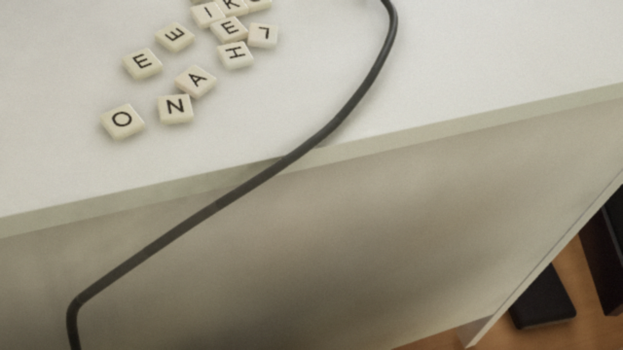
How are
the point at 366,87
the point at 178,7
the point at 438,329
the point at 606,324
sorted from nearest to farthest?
1. the point at 366,87
2. the point at 178,7
3. the point at 438,329
4. the point at 606,324

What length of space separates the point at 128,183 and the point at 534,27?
1.056 ft

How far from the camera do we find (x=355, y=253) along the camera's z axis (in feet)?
1.748

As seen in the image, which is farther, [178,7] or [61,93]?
[178,7]

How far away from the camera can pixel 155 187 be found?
34.1 cm

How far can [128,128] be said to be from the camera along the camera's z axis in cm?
35.2

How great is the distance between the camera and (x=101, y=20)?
1.344ft

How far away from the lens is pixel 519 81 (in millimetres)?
432

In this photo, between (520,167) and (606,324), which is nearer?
(520,167)

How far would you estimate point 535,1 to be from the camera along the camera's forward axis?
1.613ft

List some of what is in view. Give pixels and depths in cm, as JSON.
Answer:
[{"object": "tile", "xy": [187, 82], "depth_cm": 38.0}, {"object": "black power cable", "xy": [364, 86], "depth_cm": 39.1}]

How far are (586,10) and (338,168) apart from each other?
9.88 inches

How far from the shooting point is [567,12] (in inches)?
19.24

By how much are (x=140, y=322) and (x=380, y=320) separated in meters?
0.310

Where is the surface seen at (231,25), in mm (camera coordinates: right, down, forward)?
(-54, -100, 417)

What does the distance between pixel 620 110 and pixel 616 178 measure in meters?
0.140

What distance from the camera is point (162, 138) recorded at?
0.358 metres

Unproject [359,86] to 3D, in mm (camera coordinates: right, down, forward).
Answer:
(32, -58, 407)
